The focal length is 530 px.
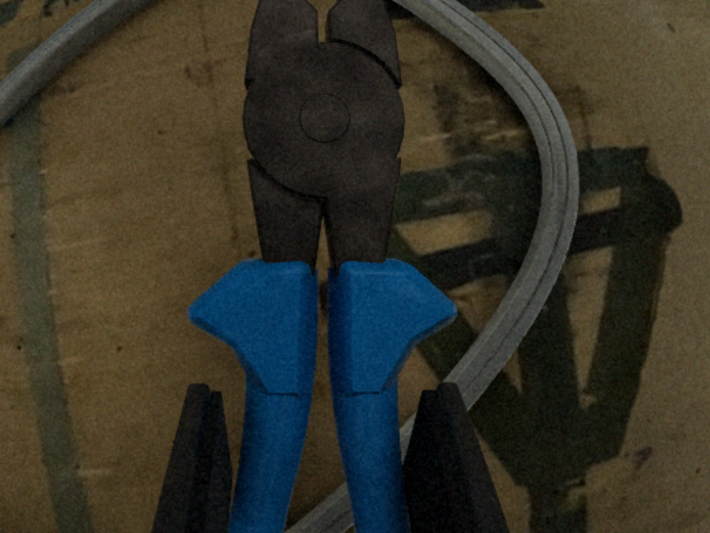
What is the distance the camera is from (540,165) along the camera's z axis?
7.37 inches

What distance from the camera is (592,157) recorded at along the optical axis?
0.617ft

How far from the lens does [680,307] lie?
18.3 centimetres

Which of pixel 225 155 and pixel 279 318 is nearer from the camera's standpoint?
pixel 279 318

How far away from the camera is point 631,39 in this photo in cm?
19.5

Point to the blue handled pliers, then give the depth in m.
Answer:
[328,147], 0.096 m

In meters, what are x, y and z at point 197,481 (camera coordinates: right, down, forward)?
(-0.025, 0.035, 0.079)

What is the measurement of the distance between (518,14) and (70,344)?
219 mm

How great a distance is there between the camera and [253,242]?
7.16 inches

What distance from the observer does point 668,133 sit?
0.190 m

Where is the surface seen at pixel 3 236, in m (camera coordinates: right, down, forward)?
(-0.140, -0.013, 0.180)

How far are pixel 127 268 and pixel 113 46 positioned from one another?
9.5cm

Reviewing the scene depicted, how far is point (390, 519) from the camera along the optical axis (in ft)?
0.343

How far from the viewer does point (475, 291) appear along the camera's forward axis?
0.595 feet

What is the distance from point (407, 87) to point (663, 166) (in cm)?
10.9

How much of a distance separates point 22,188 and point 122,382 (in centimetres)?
9.0

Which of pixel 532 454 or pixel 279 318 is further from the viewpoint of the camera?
pixel 532 454

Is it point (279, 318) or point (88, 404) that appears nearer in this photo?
point (279, 318)
